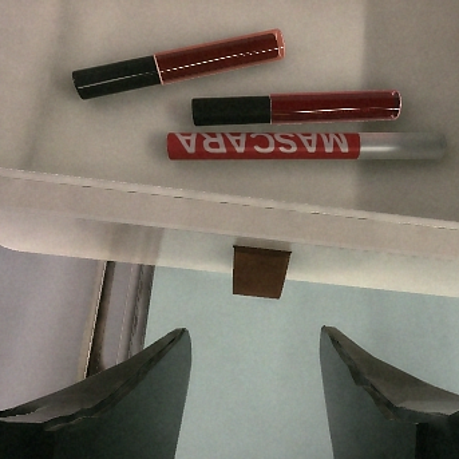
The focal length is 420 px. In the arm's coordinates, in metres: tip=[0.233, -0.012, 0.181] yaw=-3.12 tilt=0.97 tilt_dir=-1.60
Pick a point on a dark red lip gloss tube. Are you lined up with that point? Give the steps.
Dark red lip gloss tube: at (210, 60)
Spot straight below the gripper: (246, 336)
Offset right in the image ≈ -0.019 m
Offset up in the image ≈ 0.129 m
Image right, in the arm's axes = (cos(yaw), sin(yaw)) = (cos(-3.12), sin(-3.12)) = (-1.000, -0.022)
Image up, in the arm's axes = (-sin(yaw), cos(yaw)) = (0.022, -1.000)
Move = offset right · image right + offset up · image up = -0.019 · (-1.000, -0.022) + 0.129 · (0.022, -1.000) = (0.022, -0.129) m
Target = tip + move = (0.233, -0.012) + (0.022, -0.129) = (0.255, -0.141) m
Distance to move = √(0.022² + (-0.129)²) = 0.131 m
Lined up (within 0.02 m)? 0.131 ≥ 0.02, so no
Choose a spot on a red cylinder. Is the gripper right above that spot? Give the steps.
Red cylinder: at (312, 143)
Spot straight below the gripper: (246, 336)
Offset right in the image ≈ 0.030 m
Offset up in the image ≈ 0.086 m
Image right, in the arm's axes = (cos(yaw), sin(yaw)) = (cos(-3.12), sin(-3.12)) = (-1.000, -0.022)
Image up, in the arm's axes = (-sin(yaw), cos(yaw)) = (0.022, -1.000)
Move = offset right · image right + offset up · image up = 0.030 · (-1.000, -0.022) + 0.086 · (0.022, -1.000) = (-0.028, -0.087) m
Target = tip + move = (0.233, -0.012) + (-0.028, -0.087) = (0.205, -0.099) m
Distance to move = √((-0.028)² + (-0.087)²) = 0.091 m
Lined up (within 0.02 m)? 0.091 ≥ 0.02, so no
